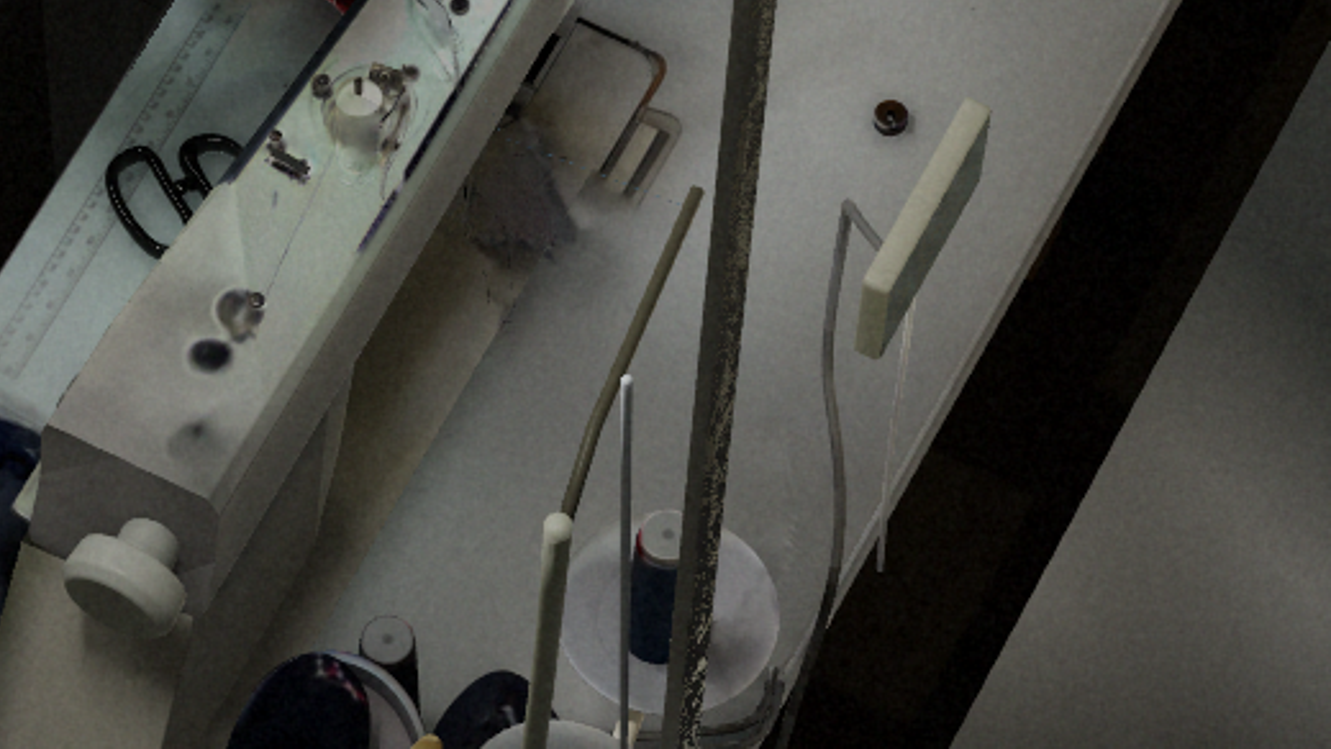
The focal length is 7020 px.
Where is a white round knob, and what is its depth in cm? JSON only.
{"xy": [116, 593], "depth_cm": 395.1}
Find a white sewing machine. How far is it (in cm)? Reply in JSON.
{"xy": [270, 286], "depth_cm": 400.9}
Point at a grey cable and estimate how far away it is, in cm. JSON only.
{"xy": [834, 291], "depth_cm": 396.5}
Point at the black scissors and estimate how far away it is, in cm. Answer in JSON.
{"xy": [170, 188], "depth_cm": 427.6}
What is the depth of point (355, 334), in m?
4.05
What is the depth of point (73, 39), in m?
5.09
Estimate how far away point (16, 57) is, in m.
4.51
